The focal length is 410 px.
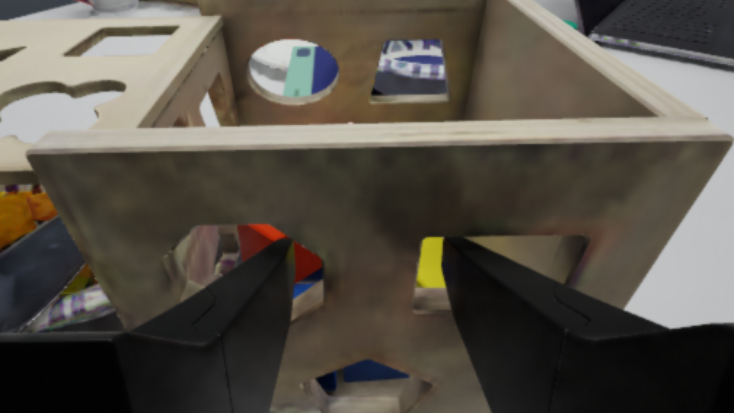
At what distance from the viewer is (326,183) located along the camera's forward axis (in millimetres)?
85

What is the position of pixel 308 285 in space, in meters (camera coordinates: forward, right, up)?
(0.178, -0.026, -0.034)

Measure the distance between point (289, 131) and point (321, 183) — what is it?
1.3cm

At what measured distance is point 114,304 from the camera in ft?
0.35

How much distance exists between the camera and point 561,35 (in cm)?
12.9

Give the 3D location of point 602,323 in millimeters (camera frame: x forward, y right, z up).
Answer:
(65, 34, -17)

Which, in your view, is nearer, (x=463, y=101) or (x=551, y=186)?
(x=551, y=186)

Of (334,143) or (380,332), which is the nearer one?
(334,143)

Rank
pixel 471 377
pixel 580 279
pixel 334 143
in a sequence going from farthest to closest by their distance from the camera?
pixel 471 377 → pixel 580 279 → pixel 334 143

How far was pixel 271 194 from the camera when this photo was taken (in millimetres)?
85

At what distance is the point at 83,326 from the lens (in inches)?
8.01

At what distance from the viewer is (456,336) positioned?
12.3 centimetres

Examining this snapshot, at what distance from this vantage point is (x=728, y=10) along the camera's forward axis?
0.60m

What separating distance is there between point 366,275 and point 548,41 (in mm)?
95

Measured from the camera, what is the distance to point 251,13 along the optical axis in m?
0.18

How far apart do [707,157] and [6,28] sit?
247 mm
